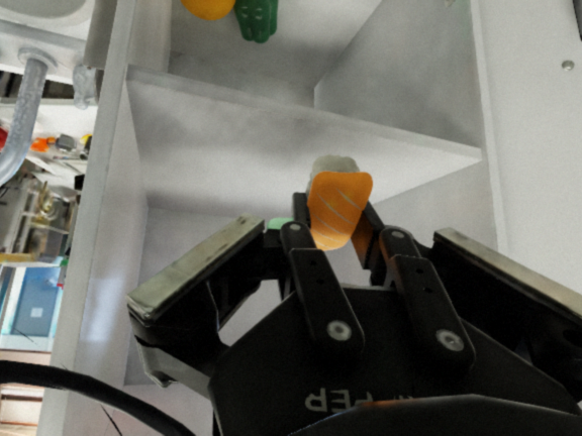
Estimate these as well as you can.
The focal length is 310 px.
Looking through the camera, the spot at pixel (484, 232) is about 9 inches away.
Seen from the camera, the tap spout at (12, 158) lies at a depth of 12 inches.
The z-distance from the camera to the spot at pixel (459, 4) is 11 inches.
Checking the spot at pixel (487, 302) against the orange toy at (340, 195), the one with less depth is the spot at pixel (487, 302).
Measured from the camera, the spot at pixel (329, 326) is 3 inches away.
